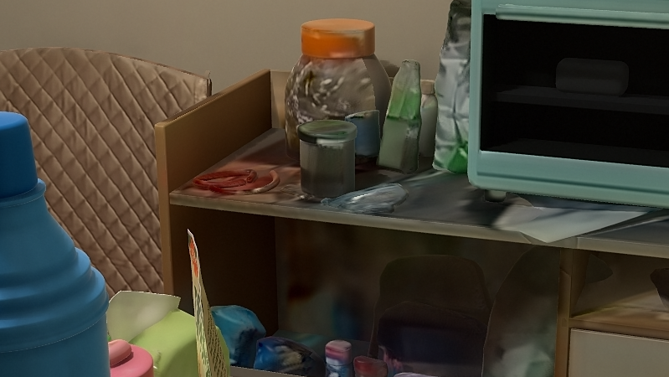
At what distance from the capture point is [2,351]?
0.72 m

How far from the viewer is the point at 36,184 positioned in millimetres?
757

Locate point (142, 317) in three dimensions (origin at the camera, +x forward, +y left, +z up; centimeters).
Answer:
(118.6, 18.0, -12.1)

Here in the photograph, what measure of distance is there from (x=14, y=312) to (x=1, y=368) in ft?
0.11

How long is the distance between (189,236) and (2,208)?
0.30 metres

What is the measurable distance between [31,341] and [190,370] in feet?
1.54

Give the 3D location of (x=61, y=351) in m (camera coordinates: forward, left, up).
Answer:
(0.743, 0.160, -0.096)

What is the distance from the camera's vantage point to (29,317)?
2.390ft

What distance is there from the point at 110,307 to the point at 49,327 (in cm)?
41.9

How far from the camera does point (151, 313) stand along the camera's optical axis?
47.04 inches

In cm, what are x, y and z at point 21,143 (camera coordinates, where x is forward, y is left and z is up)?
(73.9, 18.2, 2.6)

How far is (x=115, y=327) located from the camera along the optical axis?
1.16 metres

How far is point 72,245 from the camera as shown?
0.77 meters

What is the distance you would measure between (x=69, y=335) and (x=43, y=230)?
64 millimetres

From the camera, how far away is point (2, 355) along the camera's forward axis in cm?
72.7

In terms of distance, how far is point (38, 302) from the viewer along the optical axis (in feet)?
2.41

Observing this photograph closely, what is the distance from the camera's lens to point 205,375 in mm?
920

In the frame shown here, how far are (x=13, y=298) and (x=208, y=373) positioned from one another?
20.9cm
